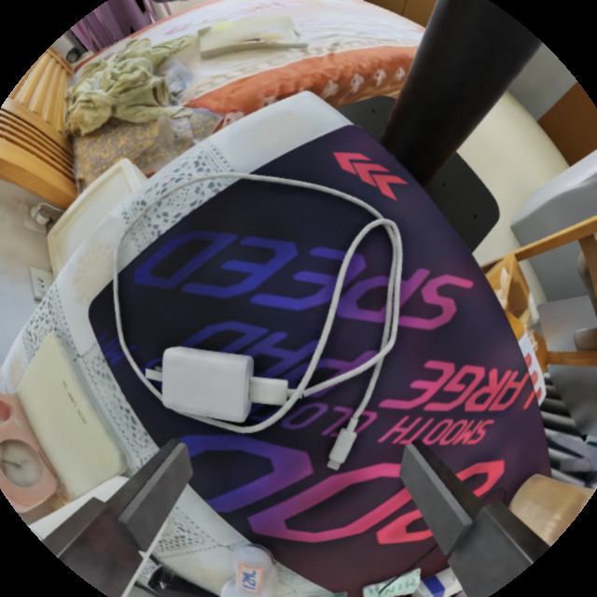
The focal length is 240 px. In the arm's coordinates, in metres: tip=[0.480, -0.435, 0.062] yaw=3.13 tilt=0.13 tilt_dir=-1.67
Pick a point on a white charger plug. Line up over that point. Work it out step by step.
White charger plug: pixel (203, 387)
Spot straight below the gripper: (295, 413)
Error right in the image ≈ -0.052 m
Error up in the image ≈ 0.022 m
Image right, in the arm's axes = (cos(yaw), sin(yaw)) = (cos(3.13), sin(3.13)) = (-1.000, 0.012)
Image up, in the arm's axes = (-sin(yaw), cos(yaw)) = (-0.012, -1.000)
Move = error right × image right + error up × image up = -0.052 × (-1.000, 0.012) + 0.022 × (-0.012, -1.000) = (0.052, -0.023) m
Target = tip + move = (0.480, -0.435) + (0.052, -0.023) = (0.532, -0.458) m
Length of the move = √(0.052² + (-0.023)²) = 0.057 m
Lined up before moving (within 0.02 m)? 0.057 ≥ 0.02, so no
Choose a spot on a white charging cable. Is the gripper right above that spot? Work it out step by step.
White charging cable: pixel (335, 299)
Spot straight below the gripper: (295, 413)
Error right in the image ≈ 0.023 m
Error up in the image ≈ 0.074 m
Image right, in the arm's axes = (cos(yaw), sin(yaw)) = (cos(3.13), sin(3.13)) = (-1.000, 0.012)
Image up, in the arm's axes = (-sin(yaw), cos(yaw)) = (-0.012, -1.000)
Move = error right × image right + error up × image up = 0.023 × (-1.000, 0.012) + 0.074 × (-0.012, -1.000) = (-0.024, -0.074) m
Target = tip + move = (0.480, -0.435) + (-0.024, -0.074) = (0.456, -0.509) m
Length of the move = √((-0.024)² + (-0.074)²) = 0.078 m
Lined up (within 0.02 m)? 0.078 ≥ 0.02, so no
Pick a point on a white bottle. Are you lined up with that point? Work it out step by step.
White bottle: pixel (261, 569)
Spot straight below the gripper: (295, 413)
Error right in the image ≈ -0.026 m
Error up in the image ≈ -0.141 m
Image right, in the arm's axes = (cos(yaw), sin(yaw)) = (cos(3.13), sin(3.13)) = (-1.000, 0.012)
Image up, in the arm's axes = (-sin(yaw), cos(yaw)) = (-0.012, -1.000)
Move = error right × image right + error up × image up = -0.026 × (-1.000, 0.012) + (-0.141) × (-0.012, -1.000) = (0.028, 0.141) m
Target = tip + move = (0.480, -0.435) + (0.028, 0.141) = (0.508, -0.294) m
Length of the move = √(0.028² + 0.141²) = 0.144 m
Lined up (within 0.02 m)? 0.144 ≥ 0.02, so no
